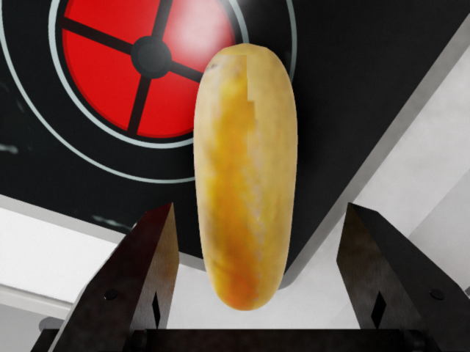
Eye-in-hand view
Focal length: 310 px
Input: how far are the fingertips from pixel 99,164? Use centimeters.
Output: That's about 7.3 centimeters.
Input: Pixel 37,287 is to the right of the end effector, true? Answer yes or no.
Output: No
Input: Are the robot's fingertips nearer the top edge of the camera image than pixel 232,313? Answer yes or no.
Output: Yes.
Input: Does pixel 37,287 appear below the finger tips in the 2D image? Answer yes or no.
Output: Yes.
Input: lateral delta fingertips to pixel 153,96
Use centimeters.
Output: Best guess: 3.8 centimeters to the left.
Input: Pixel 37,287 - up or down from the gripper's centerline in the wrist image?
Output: Down, in the image.
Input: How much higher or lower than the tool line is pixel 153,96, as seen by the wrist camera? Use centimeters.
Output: Moving 3.7 centimeters up aligns it.
